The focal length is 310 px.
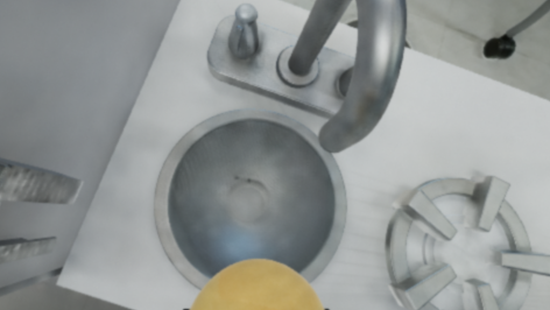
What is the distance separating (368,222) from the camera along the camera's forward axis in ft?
0.915

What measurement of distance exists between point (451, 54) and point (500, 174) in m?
0.674

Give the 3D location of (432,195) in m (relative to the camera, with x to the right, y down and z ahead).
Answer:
(0.139, 0.036, 0.285)

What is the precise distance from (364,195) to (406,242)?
52 mm

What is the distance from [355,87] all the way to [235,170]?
20.7 centimetres

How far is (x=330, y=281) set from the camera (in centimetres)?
26.4

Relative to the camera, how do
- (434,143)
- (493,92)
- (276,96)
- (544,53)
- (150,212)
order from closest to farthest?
(150,212) → (276,96) → (434,143) → (493,92) → (544,53)

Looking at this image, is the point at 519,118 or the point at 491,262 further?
the point at 519,118

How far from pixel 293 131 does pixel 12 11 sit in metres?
0.204

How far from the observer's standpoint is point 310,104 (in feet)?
0.896

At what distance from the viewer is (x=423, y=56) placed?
31.9cm

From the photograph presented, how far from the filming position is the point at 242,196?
333 millimetres

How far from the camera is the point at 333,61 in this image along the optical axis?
0.284 metres

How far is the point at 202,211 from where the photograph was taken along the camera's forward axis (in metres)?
0.304

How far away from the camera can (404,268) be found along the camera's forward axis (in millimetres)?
269

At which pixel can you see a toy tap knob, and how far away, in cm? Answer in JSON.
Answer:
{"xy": [241, 44], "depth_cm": 24.8}

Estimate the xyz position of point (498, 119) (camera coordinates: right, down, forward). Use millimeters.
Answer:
(216, -34, 319)

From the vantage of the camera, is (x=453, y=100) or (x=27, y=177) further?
(x=453, y=100)
